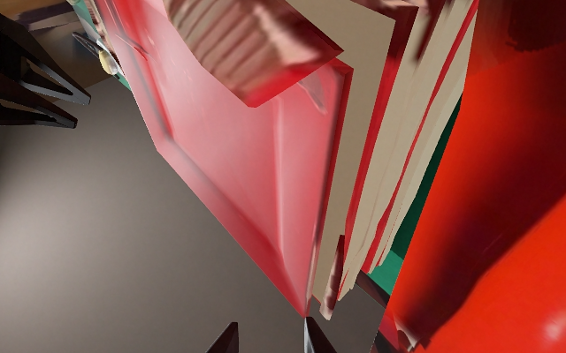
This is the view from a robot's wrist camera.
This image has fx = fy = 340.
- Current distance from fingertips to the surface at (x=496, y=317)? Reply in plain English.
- About 11.8 cm straight-line.
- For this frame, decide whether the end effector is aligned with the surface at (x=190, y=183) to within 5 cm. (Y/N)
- N
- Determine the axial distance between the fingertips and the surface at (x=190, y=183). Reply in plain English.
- 21.9 cm forward.
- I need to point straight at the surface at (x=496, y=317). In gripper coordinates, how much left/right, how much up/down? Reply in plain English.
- It's 11.4 cm right and 1.5 cm down.
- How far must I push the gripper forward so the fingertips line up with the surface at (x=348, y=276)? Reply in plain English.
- 10.1 cm more.
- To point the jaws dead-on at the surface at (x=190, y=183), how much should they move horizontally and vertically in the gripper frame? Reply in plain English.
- Shift 9.1 cm left and 1.3 cm down.
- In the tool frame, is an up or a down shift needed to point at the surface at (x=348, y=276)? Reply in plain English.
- Move the gripper down.
